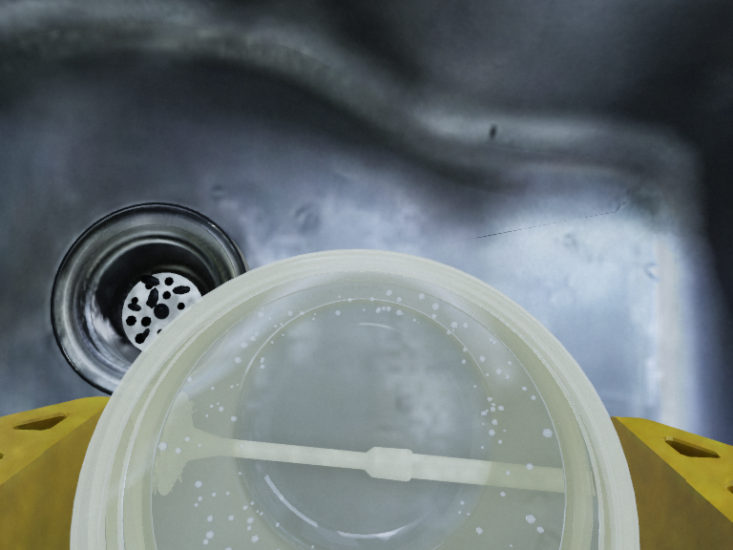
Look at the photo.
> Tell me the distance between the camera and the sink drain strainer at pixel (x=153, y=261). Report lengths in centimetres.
About 35.1 centimetres.
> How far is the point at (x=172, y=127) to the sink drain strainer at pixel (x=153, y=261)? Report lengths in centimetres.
That's roughly 8.3 centimetres.
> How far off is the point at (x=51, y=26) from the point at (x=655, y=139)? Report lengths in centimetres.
Somewhere around 34.8 centimetres.
